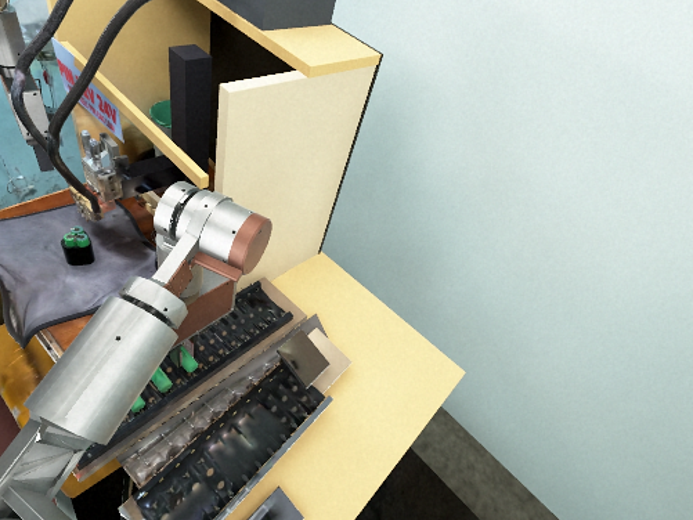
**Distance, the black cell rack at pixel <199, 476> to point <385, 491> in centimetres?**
~97.6 cm

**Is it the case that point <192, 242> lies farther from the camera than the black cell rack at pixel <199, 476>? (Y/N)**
N

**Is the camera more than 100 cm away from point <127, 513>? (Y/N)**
N

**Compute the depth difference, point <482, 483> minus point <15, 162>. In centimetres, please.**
~19.6 cm

